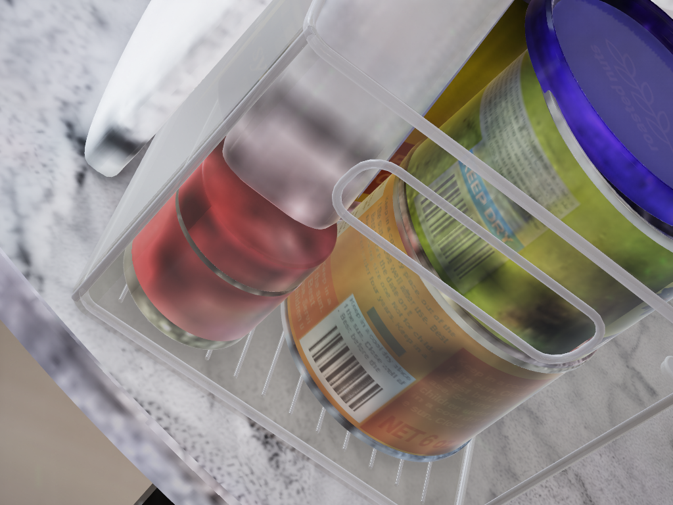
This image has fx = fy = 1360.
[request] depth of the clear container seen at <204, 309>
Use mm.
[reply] roughly 386 millimetres
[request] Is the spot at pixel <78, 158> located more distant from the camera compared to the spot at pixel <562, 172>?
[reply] yep
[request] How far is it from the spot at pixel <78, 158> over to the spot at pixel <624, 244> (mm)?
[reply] roughly 176 millimetres
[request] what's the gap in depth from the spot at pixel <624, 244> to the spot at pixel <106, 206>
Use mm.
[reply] roughly 67 millimetres
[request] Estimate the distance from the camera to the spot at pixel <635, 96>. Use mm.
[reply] roughly 389 millimetres
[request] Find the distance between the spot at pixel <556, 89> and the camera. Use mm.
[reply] roughly 361 millimetres
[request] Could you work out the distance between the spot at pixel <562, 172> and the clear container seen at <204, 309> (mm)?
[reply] roughly 107 millimetres
